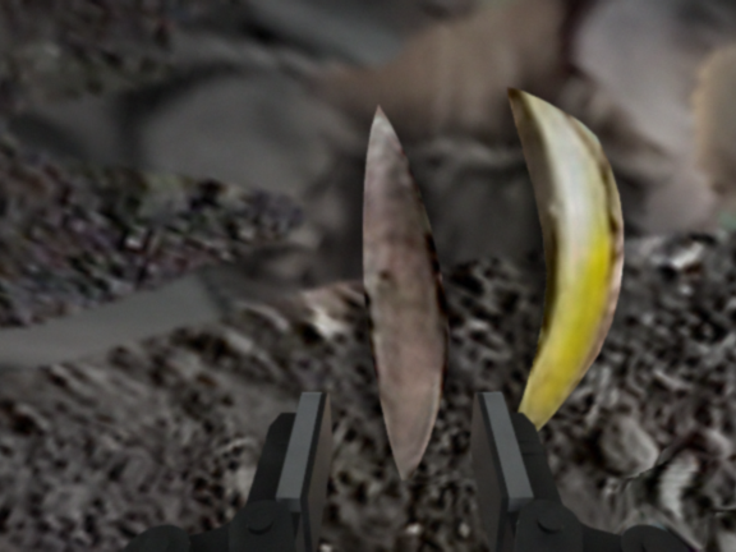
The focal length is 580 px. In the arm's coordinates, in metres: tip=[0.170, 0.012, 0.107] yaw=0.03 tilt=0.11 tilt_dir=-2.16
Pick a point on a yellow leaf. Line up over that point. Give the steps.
Yellow leaf: at (571, 285)
Going straight down, the gripper lands at: (408, 336)
Offset right in the picture ≈ 0.050 m
Offset up in the picture ≈ 0.019 m
Picture right, in the arm's axes = (cos(yaw), sin(yaw)) = (cos(0.03), sin(0.03)) = (1.000, 0.030)
Picture up, in the arm's axes = (-sin(yaw), cos(yaw)) = (-0.030, 1.000)
Move = offset right * picture right + offset up * picture up = 0.050 * (1.000, 0.030) + 0.019 * (-0.030, 1.000) = (0.049, 0.021) m
Goal = tip + move = (0.170, 0.012) + (0.049, 0.021) = (0.219, 0.033) m
Length of the move = sqrt(0.049^2 + 0.021^2) = 0.053 m
Lined up to begin with (within 0.02 m)? 0.053 >= 0.02, so no
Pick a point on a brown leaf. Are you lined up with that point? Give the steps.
Brown leaf: at (399, 320)
Going straight down, the gripper lands at: (408, 336)
Offset right in the picture ≈ -0.003 m
Offset up in the picture ≈ 0.006 m
Picture right, in the arm's axes = (cos(yaw), sin(yaw)) = (cos(0.03), sin(0.03)) = (1.000, 0.030)
Picture up, in the arm's axes = (-sin(yaw), cos(yaw)) = (-0.030, 1.000)
Move = offset right * picture right + offset up * picture up = -0.003 * (1.000, 0.030) + 0.006 * (-0.030, 1.000) = (-0.003, 0.006) m
Goal = tip + move = (0.170, 0.012) + (-0.003, 0.006) = (0.167, 0.018) m
Length of the move = sqrt((-0.003)^2 + 0.006^2) = 0.007 m
Lined up (within 0.02 m)? 0.007 < 0.02, so yes
